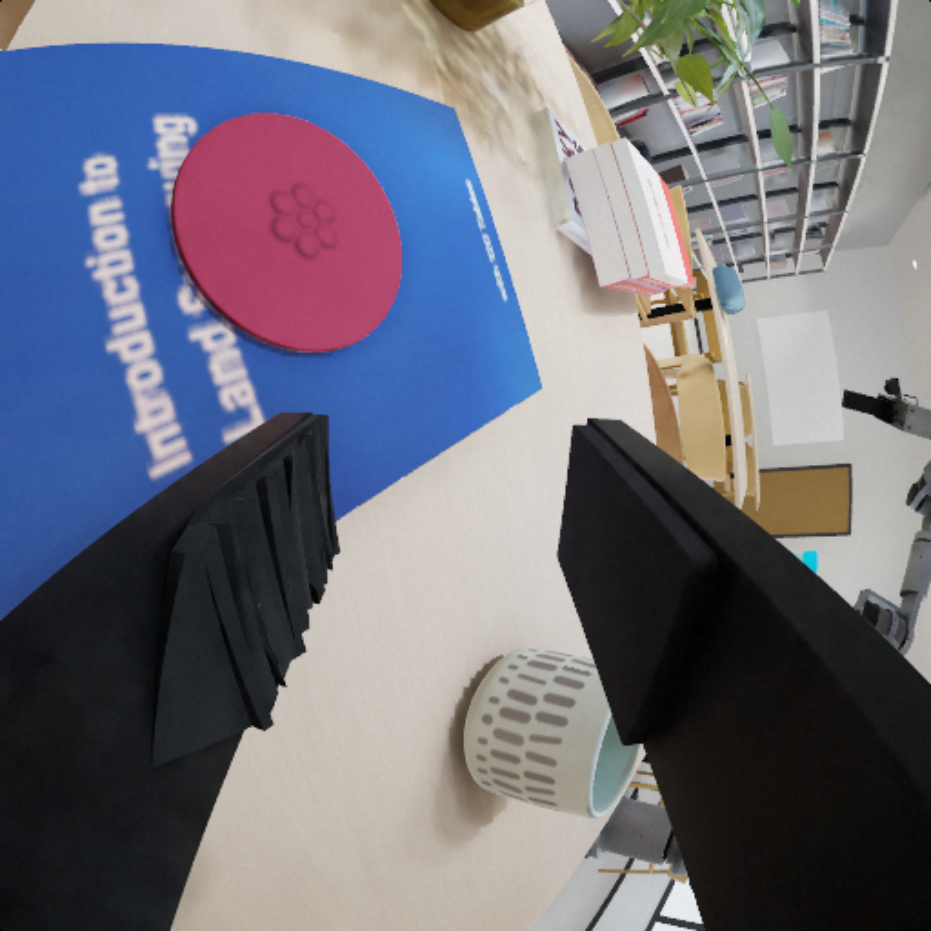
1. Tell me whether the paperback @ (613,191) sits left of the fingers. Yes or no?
no
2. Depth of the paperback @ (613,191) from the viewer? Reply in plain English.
Close to 371 mm.
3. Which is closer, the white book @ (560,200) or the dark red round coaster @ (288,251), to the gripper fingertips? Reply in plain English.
Go with the dark red round coaster.
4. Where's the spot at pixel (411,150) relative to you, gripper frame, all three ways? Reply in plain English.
19 mm to the left, 109 mm up and 135 mm forward, relative to the hand.
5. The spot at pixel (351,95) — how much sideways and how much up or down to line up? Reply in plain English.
That's 43 mm to the left and 130 mm up.
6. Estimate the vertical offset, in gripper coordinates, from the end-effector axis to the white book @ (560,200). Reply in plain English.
The up/down move of the end effector in its own frame that lines it up with the white book @ (560,200) is 143 mm up.
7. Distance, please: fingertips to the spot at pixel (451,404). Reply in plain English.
About 106 mm from the spot at pixel (451,404).
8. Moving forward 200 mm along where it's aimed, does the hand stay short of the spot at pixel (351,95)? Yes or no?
no
